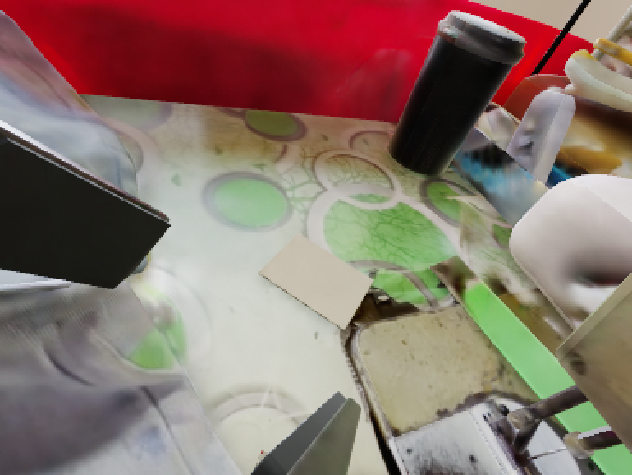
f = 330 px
**Which is further off, the beige rectangular slab at (316, 268) or the black cylindrical container at (442, 96)? Return JSON.**
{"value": "black cylindrical container"}

**Not the pixel distance, the real one: how far is the point at (496, 329) from the point at (491, 314), in centimetres? Return JSON.**
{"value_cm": 1.2}

**Give the 3D distance separating the black cylindrical container at (442, 96) and the beige rectangular slab at (316, 268). Give it in centimetres. Return JSON.**
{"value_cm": 20.1}

**Say the depth of the point at (104, 456). Give it in centimetres. Return JSON.**
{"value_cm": 12.7}

**the depth at the point at (496, 329), in centimetres? Return JSON.**
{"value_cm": 22.2}

